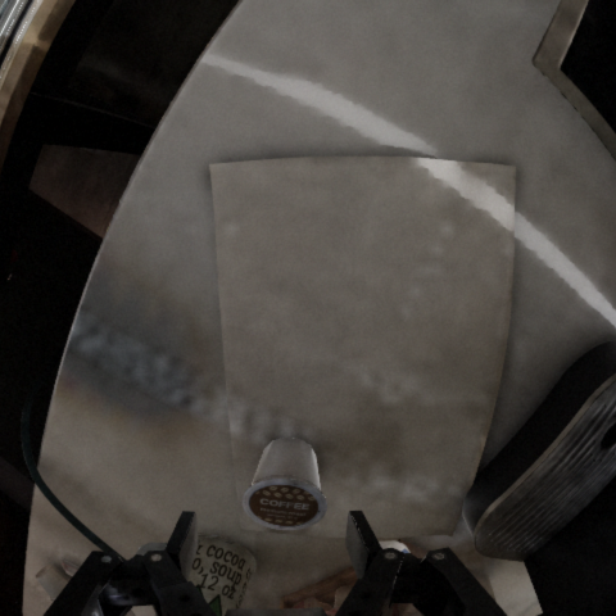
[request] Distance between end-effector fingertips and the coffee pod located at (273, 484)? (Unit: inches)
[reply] 1 in.
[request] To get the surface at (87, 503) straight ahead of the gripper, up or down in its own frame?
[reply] Down.
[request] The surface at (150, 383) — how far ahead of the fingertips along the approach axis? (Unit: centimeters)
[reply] 6 cm.
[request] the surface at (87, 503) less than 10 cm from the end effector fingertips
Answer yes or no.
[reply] No.
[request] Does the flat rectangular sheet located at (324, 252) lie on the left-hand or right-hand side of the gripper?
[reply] Right.
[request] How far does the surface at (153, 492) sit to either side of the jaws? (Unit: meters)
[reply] Left by 0.10 m.
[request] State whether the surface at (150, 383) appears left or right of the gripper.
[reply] Left.
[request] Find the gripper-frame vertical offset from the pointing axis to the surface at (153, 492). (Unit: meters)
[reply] Down by 0.04 m.
